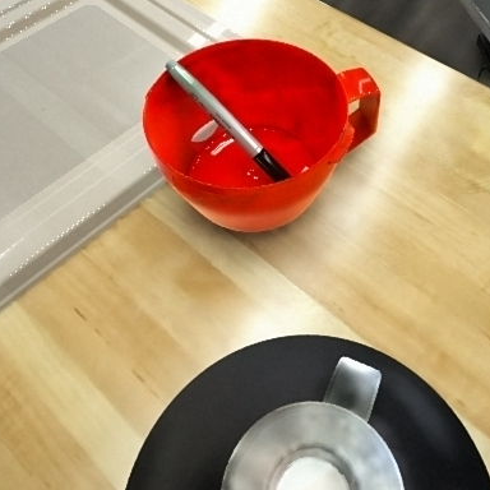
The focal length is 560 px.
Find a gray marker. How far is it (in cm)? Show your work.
Position in the image: (221, 111)
Endpoints: (167, 61), (258, 153)
Size in pixels = √((258 - 167)² + (153 - 61)²) = 129 px
Actual size ≈ 8.9 cm
Distance from the camera = focal length × actual size / size in pixels = 560 × 8.9 / 129 = 38.6 cm
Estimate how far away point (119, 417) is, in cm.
32.8
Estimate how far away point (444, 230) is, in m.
0.403
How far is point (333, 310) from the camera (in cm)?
36.7
